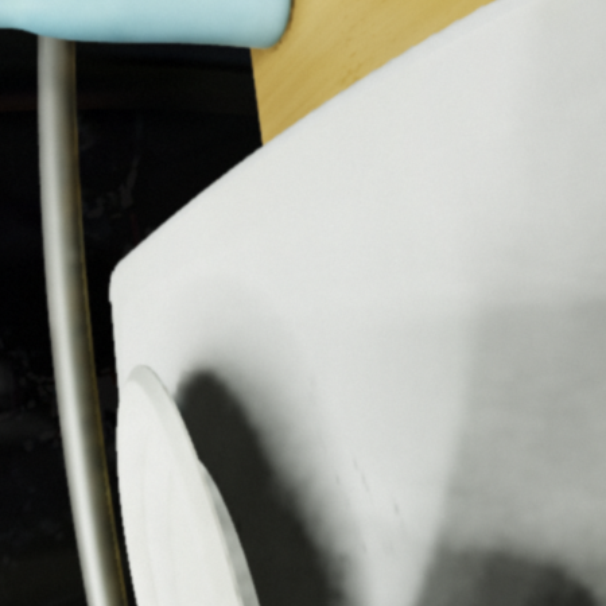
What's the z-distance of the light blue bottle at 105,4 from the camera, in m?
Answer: approximately 0.40 m
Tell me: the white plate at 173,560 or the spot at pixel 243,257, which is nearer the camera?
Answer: the spot at pixel 243,257
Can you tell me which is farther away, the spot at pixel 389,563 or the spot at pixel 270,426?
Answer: the spot at pixel 270,426
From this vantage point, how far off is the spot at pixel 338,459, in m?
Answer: approximately 0.14 m
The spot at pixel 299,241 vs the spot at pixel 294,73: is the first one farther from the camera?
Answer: no
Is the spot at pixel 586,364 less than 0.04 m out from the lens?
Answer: no
